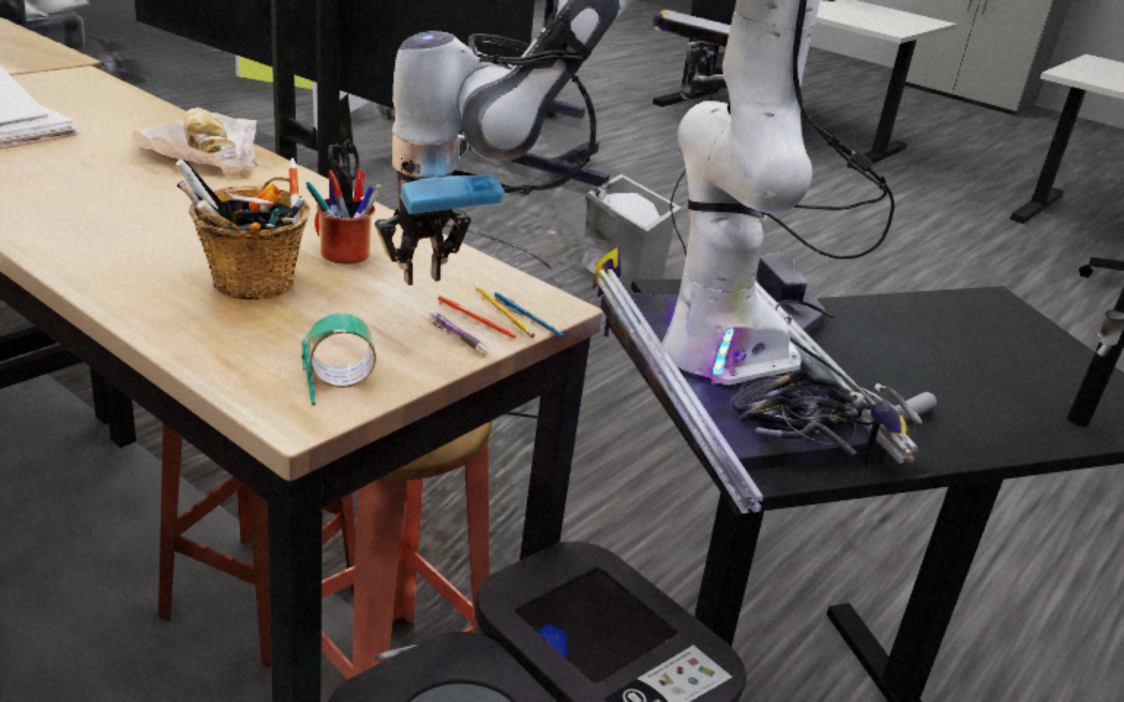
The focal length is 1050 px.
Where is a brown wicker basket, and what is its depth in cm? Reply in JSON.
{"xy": [233, 252], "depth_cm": 146.8}
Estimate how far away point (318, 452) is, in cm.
123.8
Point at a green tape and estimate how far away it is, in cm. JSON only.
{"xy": [319, 367], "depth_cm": 135.1}
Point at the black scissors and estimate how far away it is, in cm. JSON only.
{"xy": [344, 152], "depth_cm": 166.4}
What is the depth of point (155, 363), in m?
1.344
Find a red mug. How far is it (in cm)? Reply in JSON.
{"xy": [351, 243], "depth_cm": 163.6}
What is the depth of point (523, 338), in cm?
151.3
